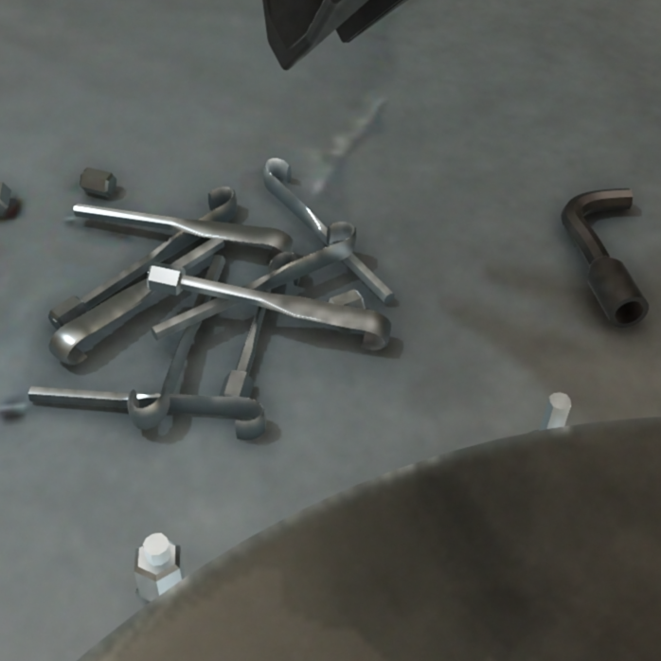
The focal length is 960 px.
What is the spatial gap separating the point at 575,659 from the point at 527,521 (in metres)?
0.04

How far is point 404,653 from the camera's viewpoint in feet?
0.49

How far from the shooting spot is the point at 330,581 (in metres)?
0.17

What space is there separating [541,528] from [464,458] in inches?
1.13

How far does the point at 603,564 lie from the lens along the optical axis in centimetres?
16.1

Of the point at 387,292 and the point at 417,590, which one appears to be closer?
the point at 417,590

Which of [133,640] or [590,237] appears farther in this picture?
[590,237]

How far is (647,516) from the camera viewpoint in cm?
17.3

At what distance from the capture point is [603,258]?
0.39m

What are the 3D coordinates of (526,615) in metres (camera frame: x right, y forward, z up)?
(0.031, 0.152, -0.045)

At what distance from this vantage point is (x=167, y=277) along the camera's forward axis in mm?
365

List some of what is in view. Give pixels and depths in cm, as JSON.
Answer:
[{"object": "loose hook bolt", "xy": [348, 247], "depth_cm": 39.4}, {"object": "metal wrench", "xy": [616, 289], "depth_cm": 37.4}, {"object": "silver hook bolt", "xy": [291, 203], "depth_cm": 42.4}]

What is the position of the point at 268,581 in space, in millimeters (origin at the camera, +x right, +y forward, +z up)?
(-11, 173, -45)

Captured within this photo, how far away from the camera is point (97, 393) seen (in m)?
0.34

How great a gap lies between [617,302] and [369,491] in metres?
0.21

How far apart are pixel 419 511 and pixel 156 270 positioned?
20.9 cm

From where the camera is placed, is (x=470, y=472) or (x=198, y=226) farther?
(x=198, y=226)

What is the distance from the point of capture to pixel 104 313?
36.4cm
